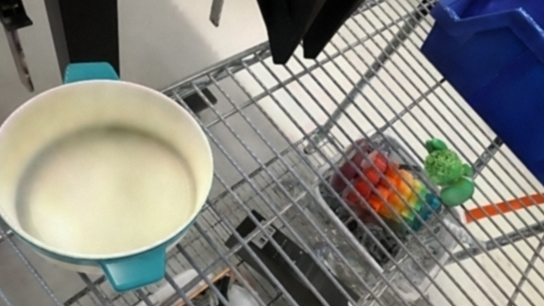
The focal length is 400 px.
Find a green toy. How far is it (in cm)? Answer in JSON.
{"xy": [437, 166], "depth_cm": 43.0}
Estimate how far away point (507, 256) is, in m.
0.449
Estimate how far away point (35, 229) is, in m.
0.272
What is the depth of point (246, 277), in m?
1.026
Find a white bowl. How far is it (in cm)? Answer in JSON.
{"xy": [126, 167], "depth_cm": 31.5}
